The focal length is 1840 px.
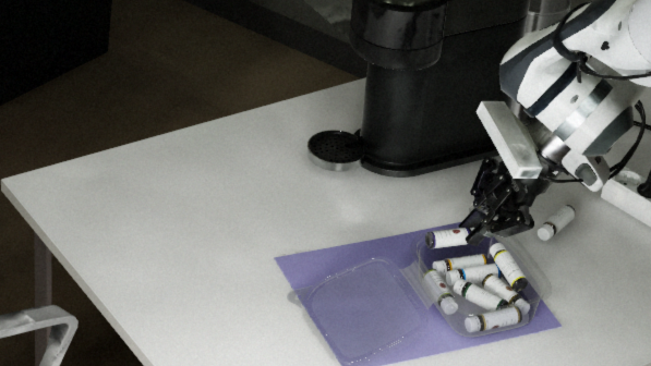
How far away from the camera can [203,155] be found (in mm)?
2799

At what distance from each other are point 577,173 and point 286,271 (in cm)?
43.3

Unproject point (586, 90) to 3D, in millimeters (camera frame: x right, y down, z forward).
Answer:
(330, -117, 2326)

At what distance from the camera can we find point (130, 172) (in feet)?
9.008

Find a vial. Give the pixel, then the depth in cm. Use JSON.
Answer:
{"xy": [459, 235], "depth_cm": 255.3}

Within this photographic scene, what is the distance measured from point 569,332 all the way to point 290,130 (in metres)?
0.598

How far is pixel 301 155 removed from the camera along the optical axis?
2.821m

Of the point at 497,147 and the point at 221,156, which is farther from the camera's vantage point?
the point at 221,156

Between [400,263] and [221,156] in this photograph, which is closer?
[400,263]

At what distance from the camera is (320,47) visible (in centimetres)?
442.7

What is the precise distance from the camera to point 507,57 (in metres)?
2.354

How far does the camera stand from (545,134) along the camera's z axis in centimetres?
244.7

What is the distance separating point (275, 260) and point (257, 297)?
0.283ft

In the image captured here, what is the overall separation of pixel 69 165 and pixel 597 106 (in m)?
0.844

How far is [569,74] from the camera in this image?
232.4 centimetres

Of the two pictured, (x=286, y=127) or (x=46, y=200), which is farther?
(x=286, y=127)

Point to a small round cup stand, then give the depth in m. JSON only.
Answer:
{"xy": [328, 156], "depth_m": 2.767}

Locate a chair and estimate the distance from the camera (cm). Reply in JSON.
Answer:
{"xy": [58, 321], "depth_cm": 250.0}

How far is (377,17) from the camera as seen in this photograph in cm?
262.9

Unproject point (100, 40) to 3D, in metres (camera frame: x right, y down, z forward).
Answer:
(-0.528, -0.334, 4.326)
